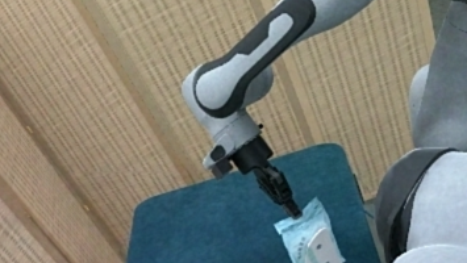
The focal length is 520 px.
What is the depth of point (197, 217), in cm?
158.6
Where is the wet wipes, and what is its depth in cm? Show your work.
Pixel: (304, 242)
Edges: (289, 254), (332, 233)
Size in pixels = √((332 - 289)² + (254 - 233)²) = 48 px
Actual size ≈ 9.8 cm
Distance = focal length · actual size / size in pixels = 520 · 9.8 / 48 = 106.2 cm
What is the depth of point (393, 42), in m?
1.814
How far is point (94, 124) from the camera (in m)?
1.986
